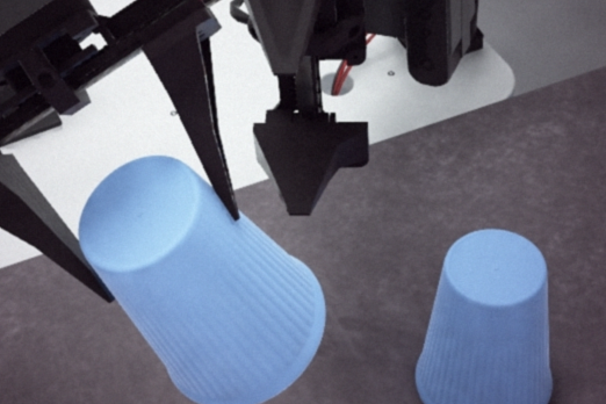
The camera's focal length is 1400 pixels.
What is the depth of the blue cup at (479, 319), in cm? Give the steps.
Actual size: about 6.5 cm
Edge pixels: (429, 319), (547, 319)
Size in the image = 547 - 429 = 118 px
Distance = focal length * actual size / size in the image = 1400 * 6.5 / 118 = 77.1 cm
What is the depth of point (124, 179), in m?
0.566
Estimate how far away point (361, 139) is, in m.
0.738
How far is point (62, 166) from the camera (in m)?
0.974
